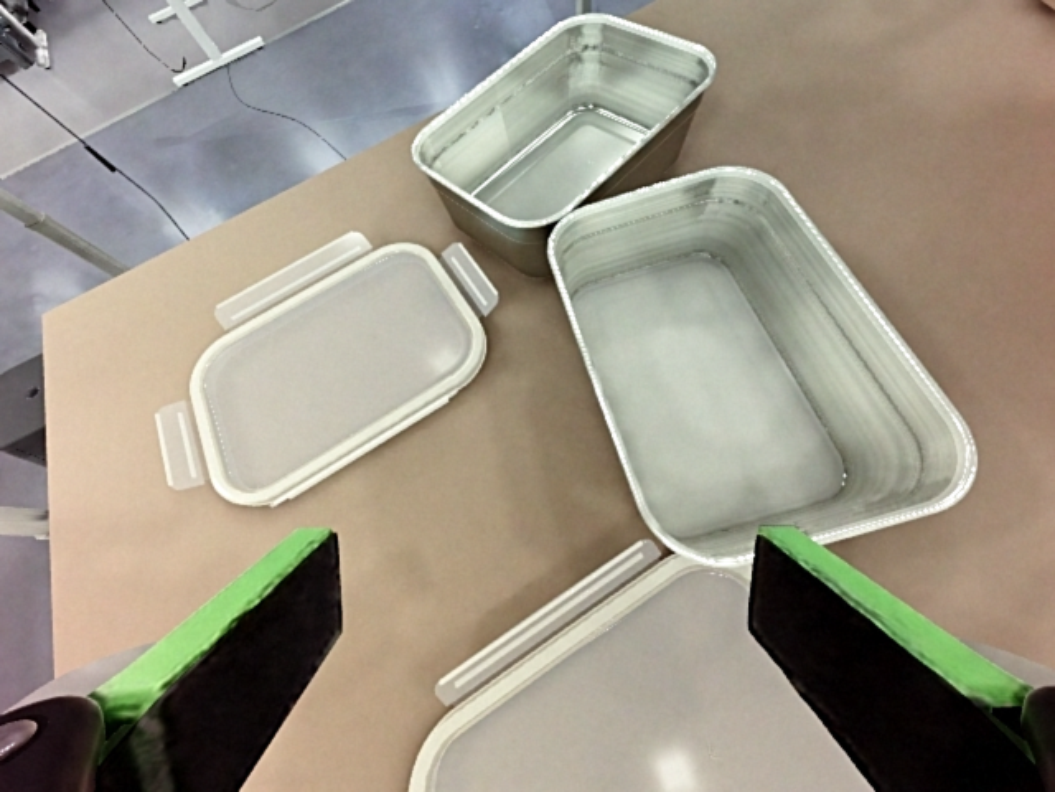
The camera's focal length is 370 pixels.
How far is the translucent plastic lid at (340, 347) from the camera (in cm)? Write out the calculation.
Actual span ~ 23.1 cm
Opposite edges: (163, 458), (476, 264)
Span in the image = sqrt((476 - 163)**2 + (458 - 264)**2) = 368 px
Distance = focal length * actual span / span in the image = 370 * 23.1 / 368 = 23.2 cm
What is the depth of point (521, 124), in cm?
29.8
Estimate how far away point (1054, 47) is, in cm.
28.4
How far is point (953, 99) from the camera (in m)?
0.28
